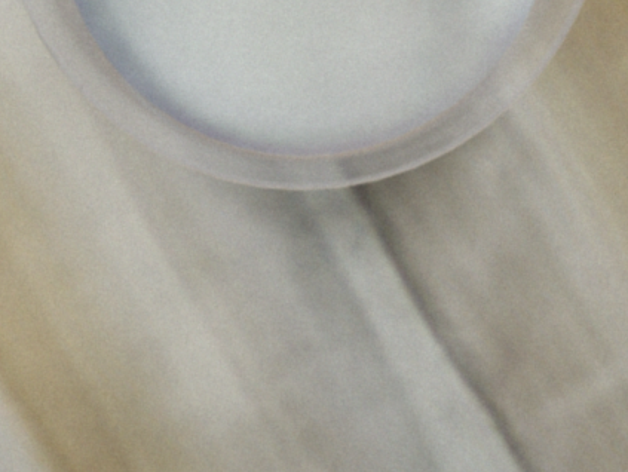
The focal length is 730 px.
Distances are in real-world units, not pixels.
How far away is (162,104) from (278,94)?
0.73 inches

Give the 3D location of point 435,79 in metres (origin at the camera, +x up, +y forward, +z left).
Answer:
(0.025, 0.116, -0.019)

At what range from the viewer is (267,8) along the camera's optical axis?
11.6cm

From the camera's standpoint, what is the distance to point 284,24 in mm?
116

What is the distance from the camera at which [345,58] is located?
0.116 meters

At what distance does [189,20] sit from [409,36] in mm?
35

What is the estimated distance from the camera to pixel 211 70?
117 mm

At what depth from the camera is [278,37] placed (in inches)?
4.57

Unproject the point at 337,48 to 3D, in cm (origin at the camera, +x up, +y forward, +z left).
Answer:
(3.0, 11.6, -0.4)

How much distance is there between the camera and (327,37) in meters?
0.116

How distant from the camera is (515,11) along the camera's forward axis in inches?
4.52

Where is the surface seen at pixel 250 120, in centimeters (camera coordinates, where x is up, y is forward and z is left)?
(1.8, 11.7, 1.0)

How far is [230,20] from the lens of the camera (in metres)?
0.116

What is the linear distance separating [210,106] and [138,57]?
0.045ft

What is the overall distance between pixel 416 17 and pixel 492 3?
1.2 cm

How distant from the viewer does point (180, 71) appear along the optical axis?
0.117 meters

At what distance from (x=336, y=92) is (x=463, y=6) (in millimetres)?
24
